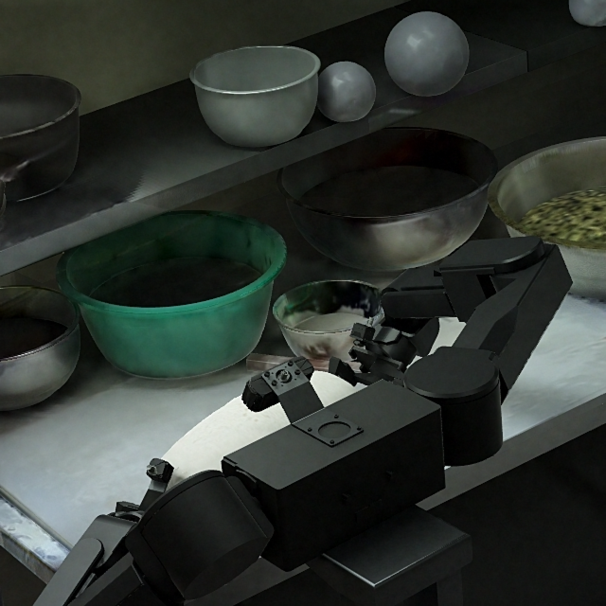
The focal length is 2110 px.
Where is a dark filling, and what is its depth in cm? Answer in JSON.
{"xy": [147, 280], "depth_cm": 350.3}
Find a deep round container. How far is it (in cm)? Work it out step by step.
Position in the image: (273, 89)
Endpoints: (196, 95), (317, 95)
Size in the image = 317 - 196 = 121 px
Real size ~ 19.2 cm
Distance = focal length * real size / size in the image = 2110 * 19.2 / 121 = 334.8 cm
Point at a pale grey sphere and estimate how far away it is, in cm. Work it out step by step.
Position in the image: (432, 42)
Endpoints: (426, 11), (426, 96)
Size in the image = 96 - 11 = 85 px
Real size ~ 13.9 cm
Distance = focal length * real size / size in the image = 2110 * 13.9 / 85 = 345.0 cm
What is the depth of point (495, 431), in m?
2.672
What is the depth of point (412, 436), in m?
2.573
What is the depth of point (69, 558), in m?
2.711
